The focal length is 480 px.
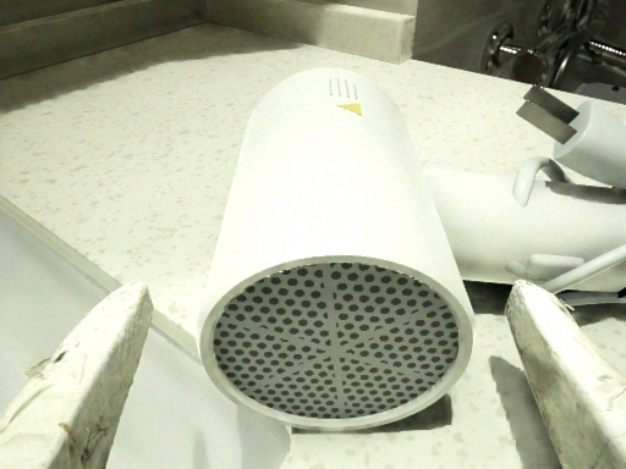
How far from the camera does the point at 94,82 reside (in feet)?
1.256

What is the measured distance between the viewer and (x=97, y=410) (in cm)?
10.1

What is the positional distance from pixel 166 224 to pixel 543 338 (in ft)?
0.561

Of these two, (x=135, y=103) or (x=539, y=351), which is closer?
(x=539, y=351)

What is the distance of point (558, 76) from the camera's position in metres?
0.509

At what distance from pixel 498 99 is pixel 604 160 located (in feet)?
0.687

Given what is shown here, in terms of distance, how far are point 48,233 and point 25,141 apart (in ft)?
0.352

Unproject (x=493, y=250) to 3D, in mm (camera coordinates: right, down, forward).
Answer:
(59, 5, 158)

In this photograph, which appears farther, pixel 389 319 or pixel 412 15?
pixel 412 15

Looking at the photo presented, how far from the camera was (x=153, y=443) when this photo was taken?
0.766 ft

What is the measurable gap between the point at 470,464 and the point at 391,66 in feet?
1.107

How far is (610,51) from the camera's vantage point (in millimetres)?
553

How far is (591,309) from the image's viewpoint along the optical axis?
0.595ft

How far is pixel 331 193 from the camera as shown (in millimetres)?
117

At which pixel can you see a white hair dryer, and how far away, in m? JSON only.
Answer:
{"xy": [335, 198], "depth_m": 0.115}

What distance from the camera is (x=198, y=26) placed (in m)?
0.513

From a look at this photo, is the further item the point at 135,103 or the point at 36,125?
the point at 135,103

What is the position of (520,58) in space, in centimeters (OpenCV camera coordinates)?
(21.8, -18.6, 50.6)
